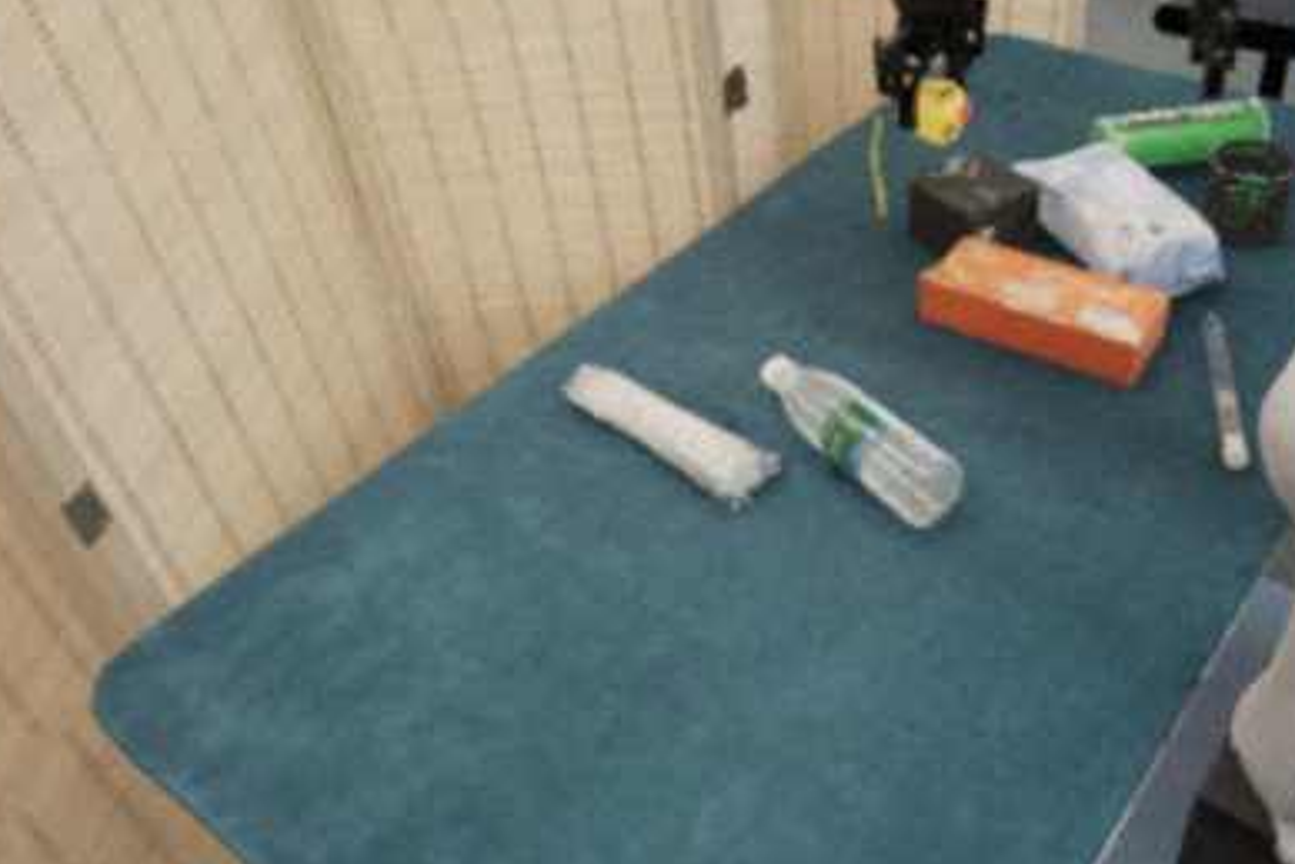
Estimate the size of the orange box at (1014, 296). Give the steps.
Real size: about 23.0 cm
Opposite edges: (931, 269), (1157, 343)
Apparent size = sqrt((1157 - 931)^2 + (343 - 269)^2) = 238 px
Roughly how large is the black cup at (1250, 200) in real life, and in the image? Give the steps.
Real size: about 12.4 cm
Opposite edges: (1245, 250), (1257, 140)
Apparent size = sqrt((1257 - 1245)^2 + (250 - 140)^2) = 111 px
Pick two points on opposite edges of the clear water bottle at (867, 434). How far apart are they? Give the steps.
Real size: about 6.2 cm
Opposite edges: (841, 466), (888, 410)
Apparent size = sqrt((888 - 841)^2 + (466 - 410)^2) = 73 px
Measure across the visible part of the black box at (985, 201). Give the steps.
Real size: about 14.3 cm
Opposite edges: (907, 201), (1040, 201)
Apparent size = 1040 - 907 = 133 px
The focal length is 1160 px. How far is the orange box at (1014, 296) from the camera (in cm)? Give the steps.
Depth = focal length * real size / apparent size = 1160 * 23.0 / 238 = 112.1 cm
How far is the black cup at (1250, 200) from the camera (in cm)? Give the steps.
Depth = focal length * real size / apparent size = 1160 * 12.4 / 111 = 129.6 cm
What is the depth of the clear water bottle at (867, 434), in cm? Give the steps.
Depth = focal length * real size / apparent size = 1160 * 6.2 / 73 = 98.5 cm
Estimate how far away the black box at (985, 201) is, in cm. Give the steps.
Depth = focal length * real size / apparent size = 1160 * 14.3 / 133 = 124.7 cm
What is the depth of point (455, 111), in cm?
127.2
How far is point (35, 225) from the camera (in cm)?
89.1
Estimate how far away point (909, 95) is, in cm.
109.2
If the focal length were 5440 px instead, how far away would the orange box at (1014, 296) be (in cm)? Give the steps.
Depth = focal length * real size / apparent size = 5440 * 23.0 / 238 = 525.7 cm
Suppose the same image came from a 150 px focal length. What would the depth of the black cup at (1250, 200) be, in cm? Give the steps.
Depth = focal length * real size / apparent size = 150 * 12.4 / 111 = 16.8 cm
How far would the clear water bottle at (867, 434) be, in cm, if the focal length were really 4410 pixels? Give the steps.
Depth = focal length * real size / apparent size = 4410 * 6.2 / 73 = 374.5 cm
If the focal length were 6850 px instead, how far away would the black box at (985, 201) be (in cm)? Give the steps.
Depth = focal length * real size / apparent size = 6850 * 14.3 / 133 = 736.5 cm
